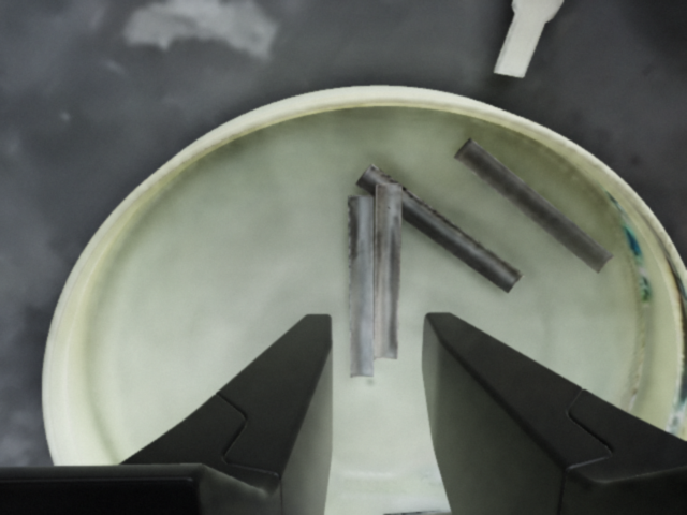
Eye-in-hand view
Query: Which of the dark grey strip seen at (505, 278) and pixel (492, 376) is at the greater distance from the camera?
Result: The dark grey strip seen at (505, 278).
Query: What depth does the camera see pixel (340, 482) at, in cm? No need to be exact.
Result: ~13cm.
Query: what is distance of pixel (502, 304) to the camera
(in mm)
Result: ~119mm.
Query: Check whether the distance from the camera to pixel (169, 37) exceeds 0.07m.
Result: Yes.
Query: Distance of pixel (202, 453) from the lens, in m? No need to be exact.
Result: ~0.06m.
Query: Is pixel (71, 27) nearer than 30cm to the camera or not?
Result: Yes.
